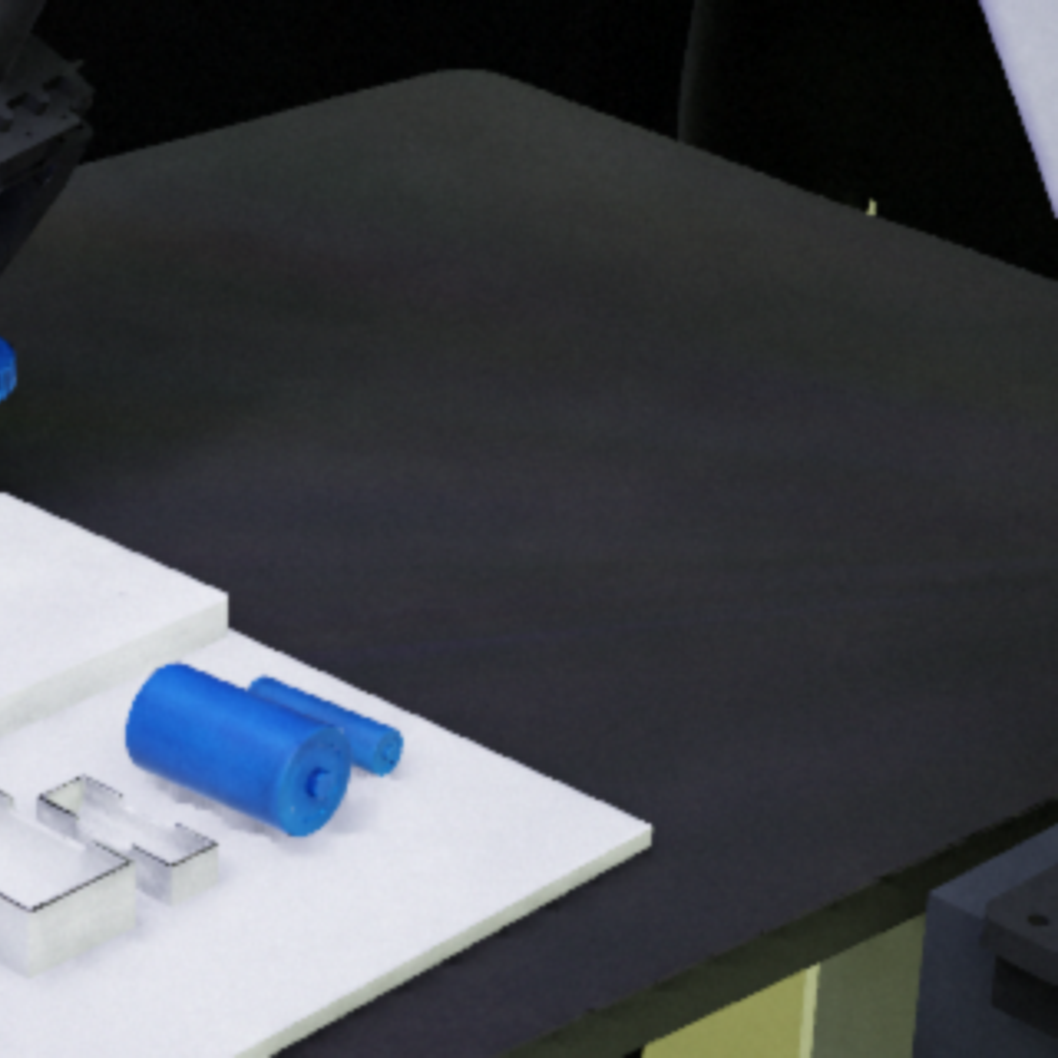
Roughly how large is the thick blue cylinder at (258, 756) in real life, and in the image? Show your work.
Actual size ≈ 6.5 cm
Edges: (132, 703), (343, 793)
Size in pixels = √((343 - 132)² + (793 - 703)²) = 229 px
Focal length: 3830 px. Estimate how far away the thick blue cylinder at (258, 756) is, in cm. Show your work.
Depth = focal length · actual size / size in pixels = 3830 · 6.5 / 229 = 108.7 cm
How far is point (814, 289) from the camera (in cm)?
146.7
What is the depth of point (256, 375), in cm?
138.8
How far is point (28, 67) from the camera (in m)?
1.21
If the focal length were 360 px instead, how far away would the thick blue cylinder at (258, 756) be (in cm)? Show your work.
Depth = focal length · actual size / size in pixels = 360 · 6.5 / 229 = 10.2 cm
